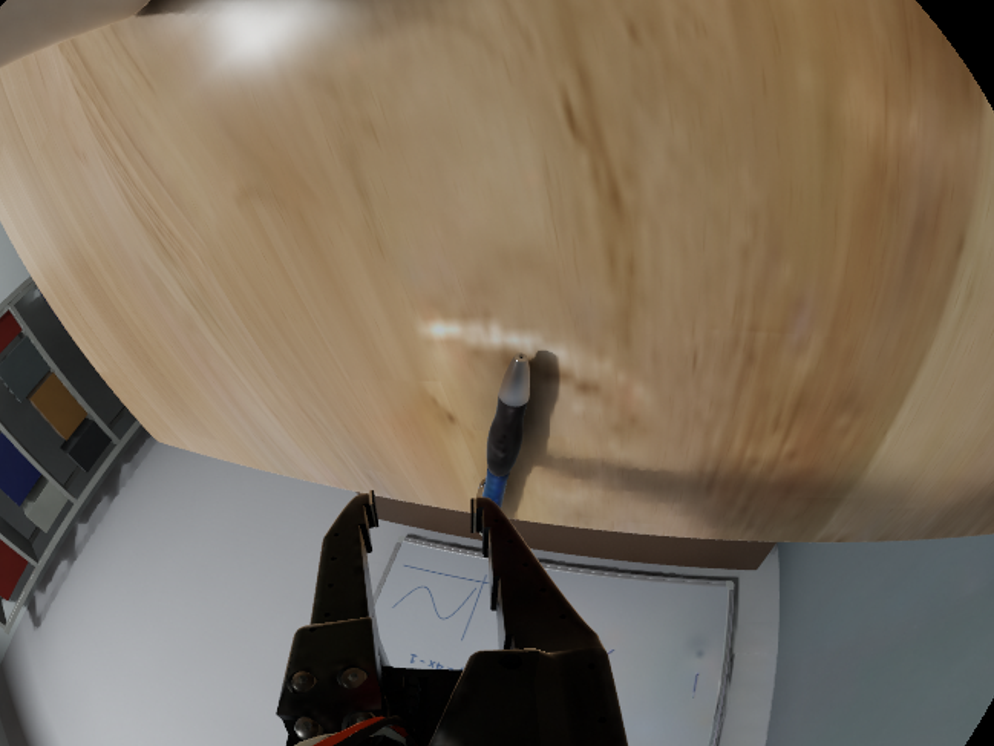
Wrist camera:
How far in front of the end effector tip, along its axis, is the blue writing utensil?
Around 1.5 cm forward.
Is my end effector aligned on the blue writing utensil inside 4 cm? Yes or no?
Yes
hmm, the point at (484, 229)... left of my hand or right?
The point at (484, 229)? right.
